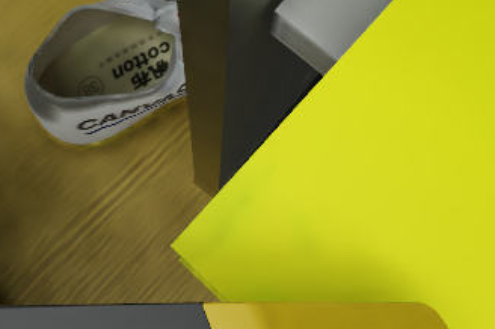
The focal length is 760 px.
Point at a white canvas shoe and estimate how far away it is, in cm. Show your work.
Location: (101, 67)
Endpoints: (90, 4), (128, 135)
Size in the image = sqrt((128 - 90)^2 + (135 - 4)^2) = 136 px
Real size ≈ 9.2 cm
Depth = focal length * real size / size in the image = 760 * 9.2 / 136 = 51.4 cm
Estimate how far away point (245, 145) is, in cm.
33.4
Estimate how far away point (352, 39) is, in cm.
18.4
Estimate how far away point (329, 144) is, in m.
0.134
